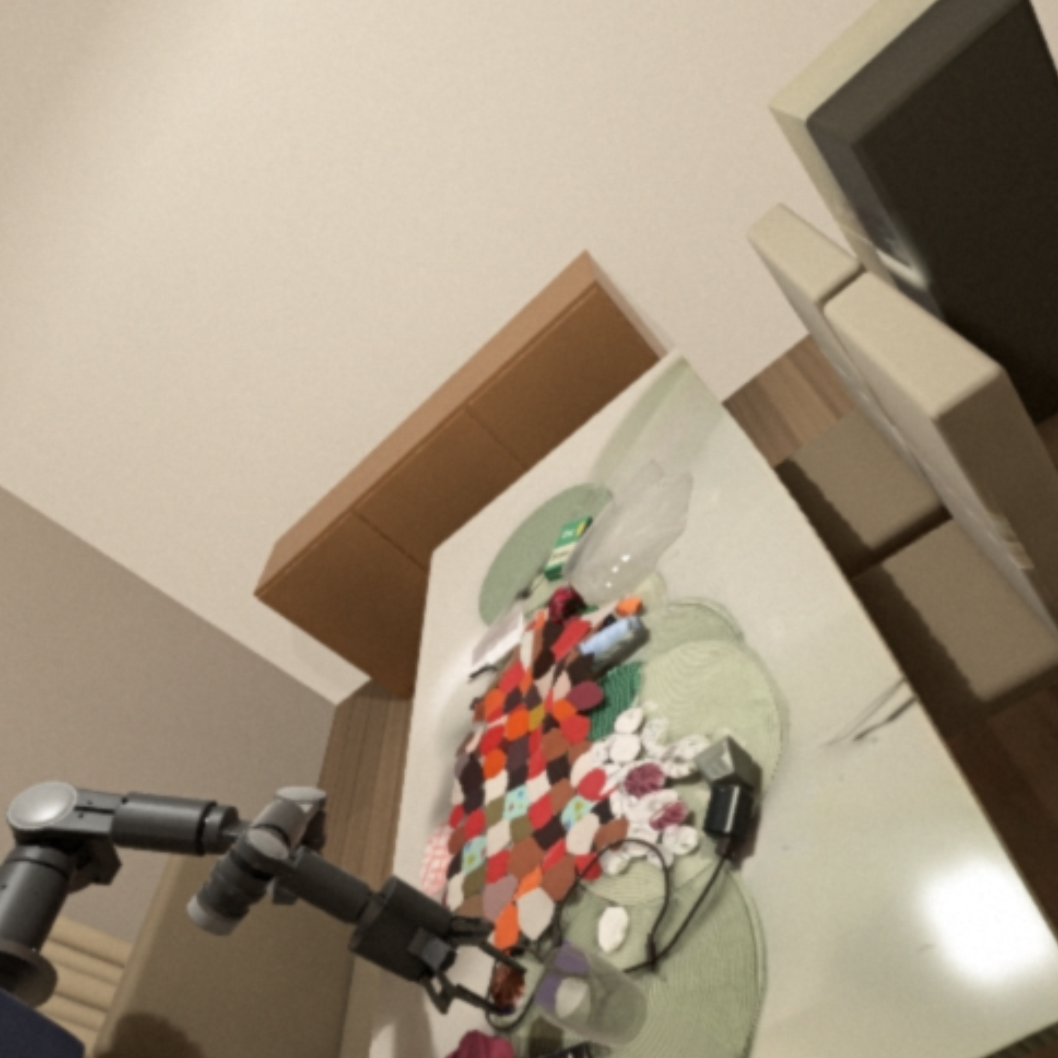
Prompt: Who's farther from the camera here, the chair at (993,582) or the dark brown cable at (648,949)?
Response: the chair

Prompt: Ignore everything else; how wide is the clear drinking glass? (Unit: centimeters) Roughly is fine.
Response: 8 cm

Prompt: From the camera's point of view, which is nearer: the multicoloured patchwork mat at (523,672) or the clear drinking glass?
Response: the clear drinking glass

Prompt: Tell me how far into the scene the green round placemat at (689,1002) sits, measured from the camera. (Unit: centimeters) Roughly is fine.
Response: 88 cm

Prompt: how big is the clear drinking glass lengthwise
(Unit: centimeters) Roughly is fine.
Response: 13 cm

